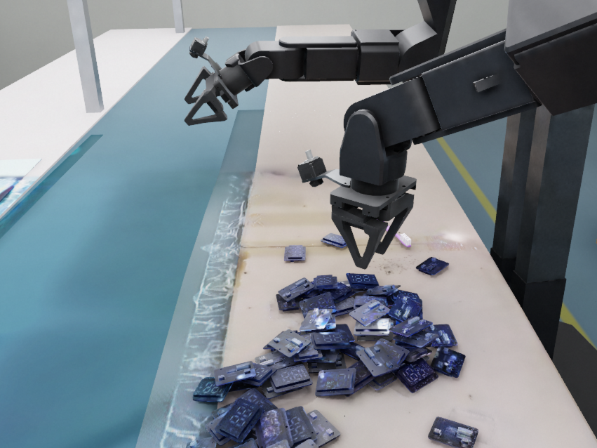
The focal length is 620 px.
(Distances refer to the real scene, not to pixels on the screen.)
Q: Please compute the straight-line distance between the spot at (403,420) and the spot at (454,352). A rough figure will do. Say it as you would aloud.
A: Thirteen centimetres
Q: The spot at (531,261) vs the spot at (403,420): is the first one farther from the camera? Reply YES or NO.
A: YES
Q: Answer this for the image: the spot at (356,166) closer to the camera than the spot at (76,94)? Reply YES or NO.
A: YES
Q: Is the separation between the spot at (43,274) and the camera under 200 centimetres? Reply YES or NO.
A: YES
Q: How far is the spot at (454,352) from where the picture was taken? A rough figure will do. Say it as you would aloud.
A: Seventy-three centimetres
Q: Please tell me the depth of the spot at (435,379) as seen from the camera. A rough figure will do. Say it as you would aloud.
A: Seventy centimetres
